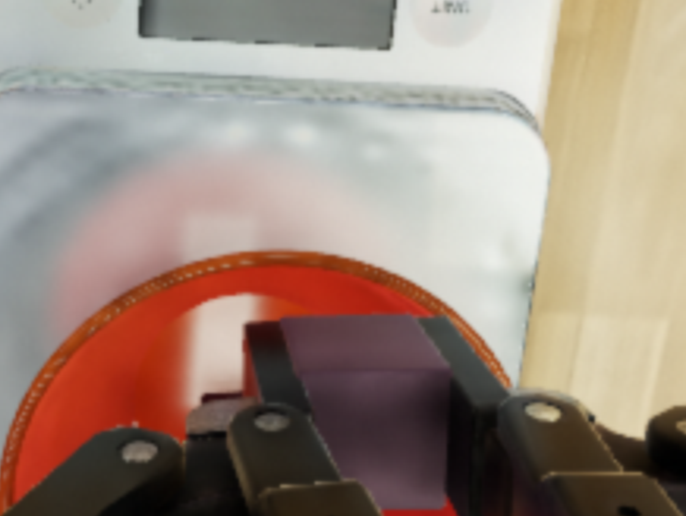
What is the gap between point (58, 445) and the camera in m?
0.202

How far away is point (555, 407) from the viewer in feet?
0.437

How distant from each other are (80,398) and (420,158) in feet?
0.334

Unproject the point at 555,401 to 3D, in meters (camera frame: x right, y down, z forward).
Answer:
(0.029, 0.020, 0.134)

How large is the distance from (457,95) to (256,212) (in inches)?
2.31

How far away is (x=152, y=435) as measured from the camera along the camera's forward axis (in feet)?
0.387

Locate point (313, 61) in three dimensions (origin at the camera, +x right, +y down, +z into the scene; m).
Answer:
(-0.008, -0.049, 0.220)

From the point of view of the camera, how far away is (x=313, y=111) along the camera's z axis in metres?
0.216

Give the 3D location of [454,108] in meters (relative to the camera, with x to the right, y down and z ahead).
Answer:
(0.027, -0.037, 0.224)

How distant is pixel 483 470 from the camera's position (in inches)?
5.63

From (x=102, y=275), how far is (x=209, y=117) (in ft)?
0.157

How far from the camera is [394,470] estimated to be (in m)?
0.153

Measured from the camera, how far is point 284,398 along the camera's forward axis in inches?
5.47

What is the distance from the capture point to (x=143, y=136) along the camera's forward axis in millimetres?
209

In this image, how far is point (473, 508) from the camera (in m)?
0.145
